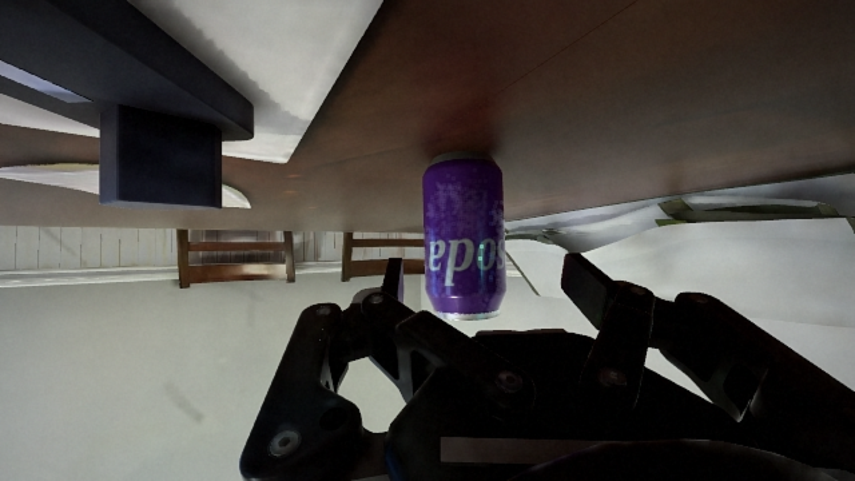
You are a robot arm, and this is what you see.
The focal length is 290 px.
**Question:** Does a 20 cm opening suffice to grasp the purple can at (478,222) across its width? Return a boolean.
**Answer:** true

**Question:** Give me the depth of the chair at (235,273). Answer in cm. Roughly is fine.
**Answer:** Depth: 125 cm.

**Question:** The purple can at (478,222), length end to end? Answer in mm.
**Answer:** It comes to about 124 mm.

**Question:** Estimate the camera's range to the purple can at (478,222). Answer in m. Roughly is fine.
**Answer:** Somewhere near 0.21 m.

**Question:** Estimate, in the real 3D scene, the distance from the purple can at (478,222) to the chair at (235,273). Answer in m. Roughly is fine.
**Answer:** 1.35 m or so.

